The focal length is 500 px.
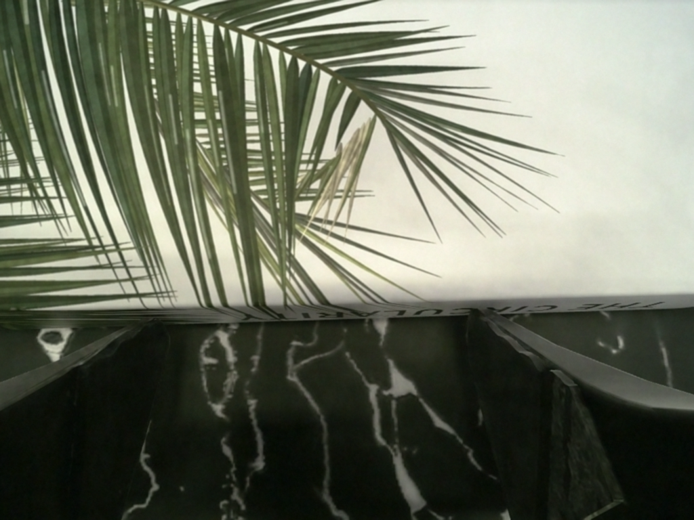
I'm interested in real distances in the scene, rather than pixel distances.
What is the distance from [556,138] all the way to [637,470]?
0.10 meters

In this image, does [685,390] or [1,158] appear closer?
[1,158]

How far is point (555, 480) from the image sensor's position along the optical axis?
0.10m

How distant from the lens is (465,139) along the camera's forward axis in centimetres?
14.0

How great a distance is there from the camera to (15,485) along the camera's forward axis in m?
0.08

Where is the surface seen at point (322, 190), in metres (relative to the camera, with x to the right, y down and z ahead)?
(-0.007, -0.019, 0.136)

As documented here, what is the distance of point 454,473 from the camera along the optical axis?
157 millimetres

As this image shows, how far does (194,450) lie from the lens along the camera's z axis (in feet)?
0.52

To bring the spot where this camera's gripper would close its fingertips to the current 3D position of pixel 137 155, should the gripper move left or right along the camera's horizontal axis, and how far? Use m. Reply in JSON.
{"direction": "left", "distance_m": 0.050}

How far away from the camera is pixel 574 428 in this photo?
0.09 meters

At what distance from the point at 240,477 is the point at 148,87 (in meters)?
0.12

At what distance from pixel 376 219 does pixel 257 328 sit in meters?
0.06

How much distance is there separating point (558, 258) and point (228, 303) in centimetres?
8.7

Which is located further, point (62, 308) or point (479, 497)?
point (479, 497)

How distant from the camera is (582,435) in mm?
83

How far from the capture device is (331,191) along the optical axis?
0.447ft

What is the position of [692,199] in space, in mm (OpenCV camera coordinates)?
(95, -17, 136)

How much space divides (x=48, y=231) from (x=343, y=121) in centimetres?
8.6

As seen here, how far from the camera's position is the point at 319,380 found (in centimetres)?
16.3

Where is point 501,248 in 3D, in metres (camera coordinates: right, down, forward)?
(0.041, -0.003, 0.133)

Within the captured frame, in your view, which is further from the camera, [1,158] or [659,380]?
[659,380]

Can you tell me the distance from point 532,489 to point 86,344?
14.2cm

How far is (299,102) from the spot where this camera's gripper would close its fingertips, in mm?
58

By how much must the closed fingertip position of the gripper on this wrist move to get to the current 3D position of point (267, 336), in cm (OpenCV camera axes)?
(-1.8, 1.3, 2.5)

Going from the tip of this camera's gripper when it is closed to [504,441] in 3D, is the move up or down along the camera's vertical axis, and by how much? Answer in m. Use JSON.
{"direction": "down", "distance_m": 0.031}
